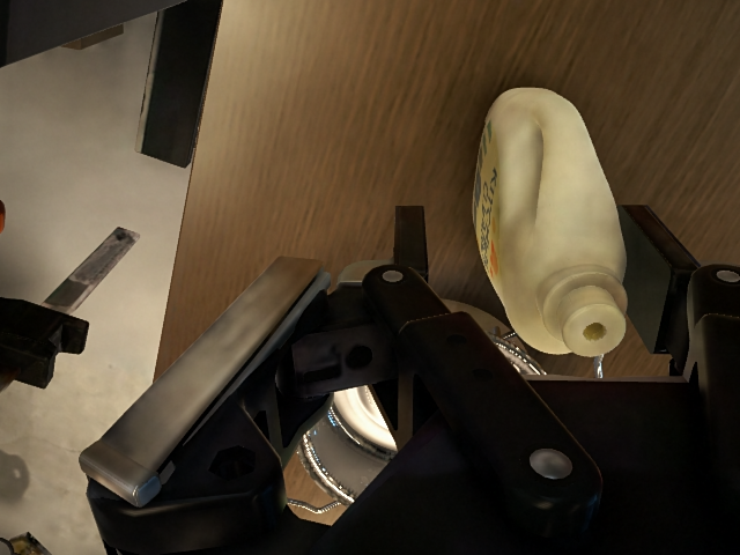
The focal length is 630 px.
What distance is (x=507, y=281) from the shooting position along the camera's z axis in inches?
6.36

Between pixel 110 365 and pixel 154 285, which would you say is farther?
pixel 110 365

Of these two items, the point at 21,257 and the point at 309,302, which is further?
the point at 21,257

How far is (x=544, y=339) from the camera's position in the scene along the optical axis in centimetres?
15.5

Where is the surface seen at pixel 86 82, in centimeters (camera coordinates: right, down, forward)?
(-41.3, -28.4, 91.9)

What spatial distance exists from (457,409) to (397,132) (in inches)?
5.64

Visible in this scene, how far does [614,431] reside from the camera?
3.45 inches

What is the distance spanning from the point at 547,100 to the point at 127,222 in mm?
969

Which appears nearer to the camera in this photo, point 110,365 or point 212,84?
point 212,84

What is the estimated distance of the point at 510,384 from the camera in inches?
3.40

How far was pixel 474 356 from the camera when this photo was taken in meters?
0.092

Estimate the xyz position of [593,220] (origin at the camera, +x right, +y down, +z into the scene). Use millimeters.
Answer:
(51, -13, 143)

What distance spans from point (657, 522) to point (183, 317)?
20.9 centimetres

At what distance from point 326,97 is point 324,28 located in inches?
0.84

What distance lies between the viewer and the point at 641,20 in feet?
0.624

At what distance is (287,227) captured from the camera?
0.754ft

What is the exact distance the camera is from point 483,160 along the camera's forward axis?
7.67 inches
